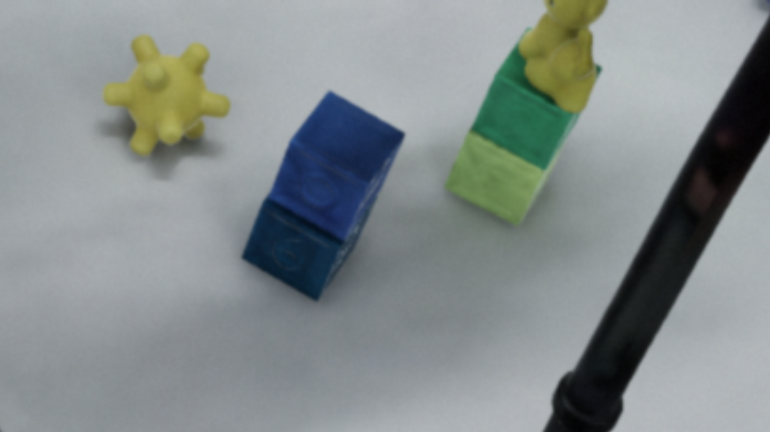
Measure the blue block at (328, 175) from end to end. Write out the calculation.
Actual span ≈ 7.3 cm
Edges: (304, 218), (366, 111)
Span in the image = √((366 − 304)² + (218 − 111)²) = 124 px
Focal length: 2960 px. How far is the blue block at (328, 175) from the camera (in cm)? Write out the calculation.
Distance = focal length × actual span / span in the image = 2960 × 7.3 / 124 = 174.3 cm
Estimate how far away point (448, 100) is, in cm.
194.7
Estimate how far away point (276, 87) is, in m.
1.904
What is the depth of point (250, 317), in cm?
177.6
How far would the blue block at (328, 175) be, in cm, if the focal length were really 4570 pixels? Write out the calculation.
Distance = focal length × actual span / span in the image = 4570 × 7.3 / 124 = 269.0 cm
